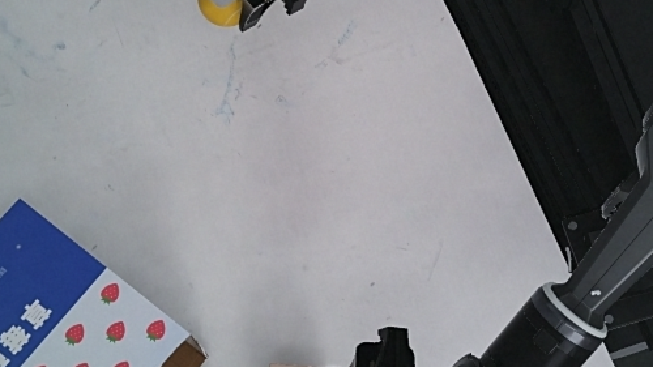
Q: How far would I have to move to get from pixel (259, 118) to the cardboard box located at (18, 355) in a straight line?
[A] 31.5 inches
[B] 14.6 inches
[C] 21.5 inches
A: B
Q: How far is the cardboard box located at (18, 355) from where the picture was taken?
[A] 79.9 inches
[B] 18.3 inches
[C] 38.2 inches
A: C
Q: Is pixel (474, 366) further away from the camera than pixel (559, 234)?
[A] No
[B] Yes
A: A
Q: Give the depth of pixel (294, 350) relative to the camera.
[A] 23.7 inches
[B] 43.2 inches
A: B
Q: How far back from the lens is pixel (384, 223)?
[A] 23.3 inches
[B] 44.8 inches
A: B
